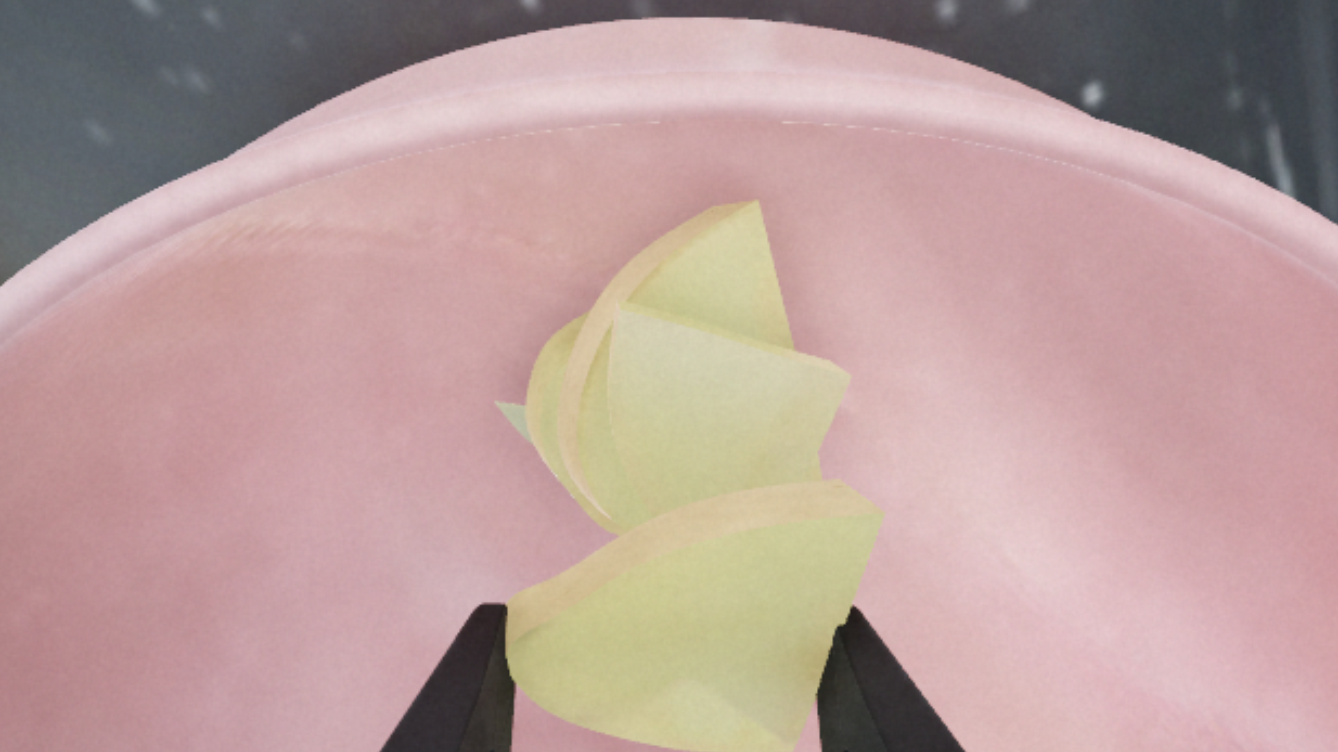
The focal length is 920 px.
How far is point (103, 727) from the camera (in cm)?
11.1
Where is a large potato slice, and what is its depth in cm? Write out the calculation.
Position in the image: (703, 633)
Endpoints: (507, 616), (847, 616)
Size in the image = 847 - 507 = 340 px
Actual size ≈ 3.7 cm
Distance from the camera = focal length × actual size / size in the image = 920 × 3.7 / 340 = 10.0 cm
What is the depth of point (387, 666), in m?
0.151
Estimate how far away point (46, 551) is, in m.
0.097
